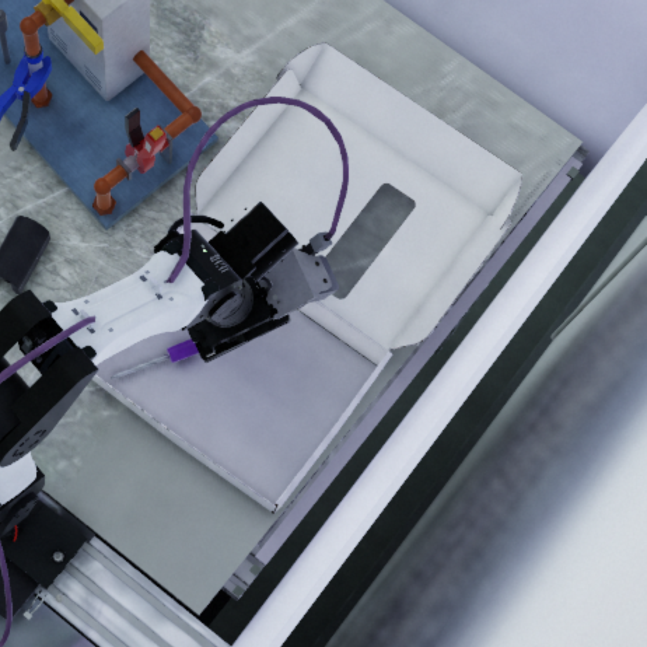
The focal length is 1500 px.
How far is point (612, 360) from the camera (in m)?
1.302
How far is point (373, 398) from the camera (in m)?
1.674
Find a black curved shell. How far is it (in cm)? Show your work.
Location: (13, 249)
Edge pixels: (4, 281), (37, 221)
Span in pixels = √((37 - 4)² + (281 - 221)²) = 68 px
True span ≈ 7.8 cm
Distance = focal length · true span / span in pixels = 1500 · 7.8 / 68 = 172.1 cm
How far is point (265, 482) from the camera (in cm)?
165.3
